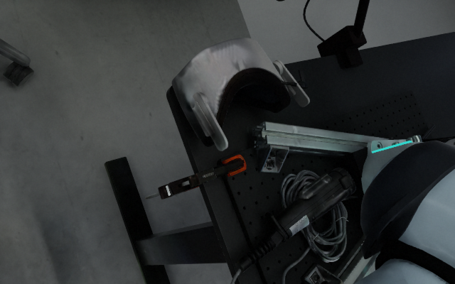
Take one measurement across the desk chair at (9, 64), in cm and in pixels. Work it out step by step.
True span ≈ 8.8 cm
Edges: (2, 74), (20, 51)
Span in the image = √((20 - 2)² + (74 - 51)²) = 29 px
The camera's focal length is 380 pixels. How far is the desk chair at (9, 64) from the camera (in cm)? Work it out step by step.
Depth = focal length · true span / span in the image = 380 · 8.8 / 29 = 115.3 cm
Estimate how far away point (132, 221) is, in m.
1.178
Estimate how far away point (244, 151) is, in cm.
63.9
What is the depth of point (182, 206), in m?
1.316
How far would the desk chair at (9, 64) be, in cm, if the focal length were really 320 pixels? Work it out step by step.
Depth = focal length · true span / span in the image = 320 · 8.8 / 29 = 97.1 cm
